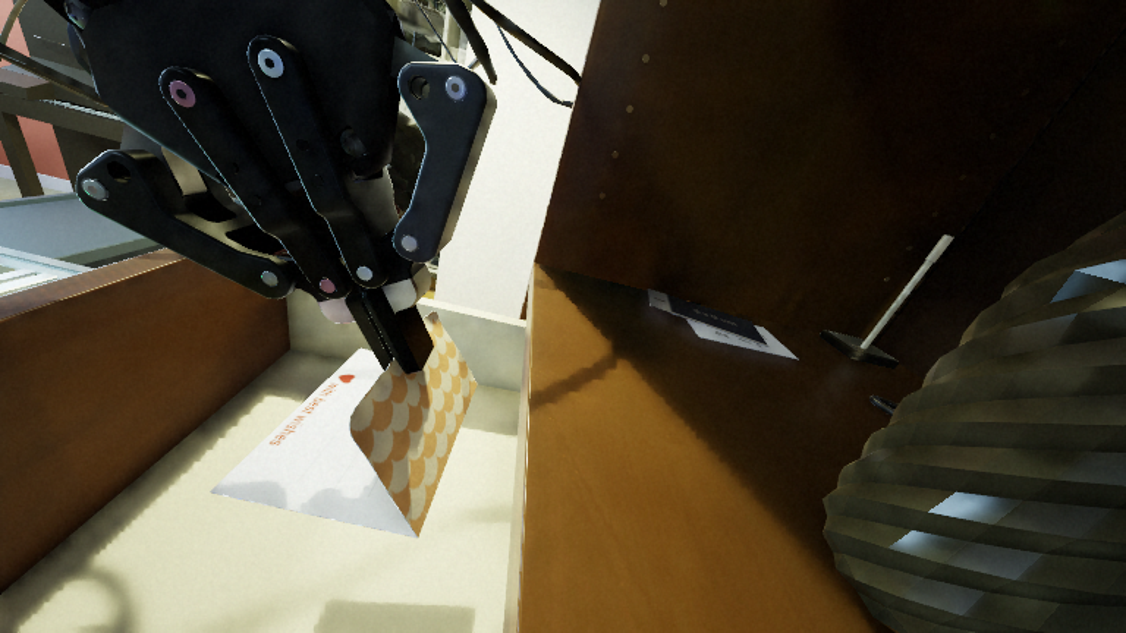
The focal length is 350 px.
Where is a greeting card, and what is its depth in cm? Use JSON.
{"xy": [362, 440], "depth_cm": 10.8}
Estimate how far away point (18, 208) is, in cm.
110.8
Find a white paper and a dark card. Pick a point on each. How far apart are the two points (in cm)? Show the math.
White paper: at (777, 346), depth ≈ 28.7 cm
Dark card: at (666, 301), depth ≈ 30.4 cm
Offset in the image plane ≈ 9.5 cm
Depth offset = 30.4 − 28.7 = 1.7 cm
Straight-line distance = √(offset in the image plane² + depth offset²) = √(9.5² + 1.7²) = 9.7 cm
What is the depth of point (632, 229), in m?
0.301
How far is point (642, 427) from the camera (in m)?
0.153
